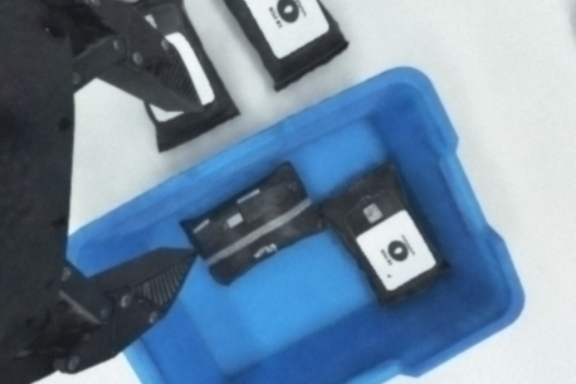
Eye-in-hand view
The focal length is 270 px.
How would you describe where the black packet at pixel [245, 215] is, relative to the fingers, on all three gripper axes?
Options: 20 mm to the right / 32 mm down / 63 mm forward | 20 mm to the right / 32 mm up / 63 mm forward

20 mm to the right / 32 mm down / 63 mm forward

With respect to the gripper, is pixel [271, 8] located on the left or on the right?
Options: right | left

right

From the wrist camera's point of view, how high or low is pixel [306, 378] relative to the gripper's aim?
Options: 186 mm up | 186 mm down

186 mm down

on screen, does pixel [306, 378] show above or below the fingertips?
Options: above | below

below

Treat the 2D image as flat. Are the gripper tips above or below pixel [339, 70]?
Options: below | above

below

